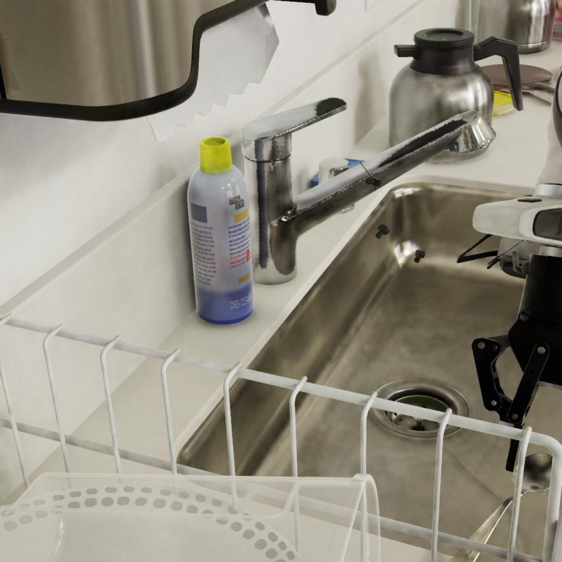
1. Taking depth into account, what's the distance between the faucet at column 273, row 218 and the bottle at column 230, row 271 (cm)? Leave out the unit.
10.3
2. Please report the distance between the lens and the bottle at column 230, row 271. Use cm. Leave out the unit.
93.4
3. the camera and the faucet at column 273, row 218 less than 200 cm apart? (yes/no)
yes
4. Estimate depth: the dish drainer at column 470, row 423. Use cm. Leave out the unit.
50.3
5. Are the camera and the spot at pixel column 113, row 107 separated by more than 110 cm? (yes/no)
no
6. Is the spot at pixel column 501, row 154 in excess of 300 cm from the lens? (yes/no)
no
7. I want to know how far the dish drainer at column 470, row 423 is from the spot at pixel column 113, row 107. Use cm. Leave out the unit.
26.4
8. In terms of distance from the camera, by what margin does the spot at pixel column 541, row 50 exceed the spot at pixel column 515, row 166 (cm)? Leave out the unit.
55.8
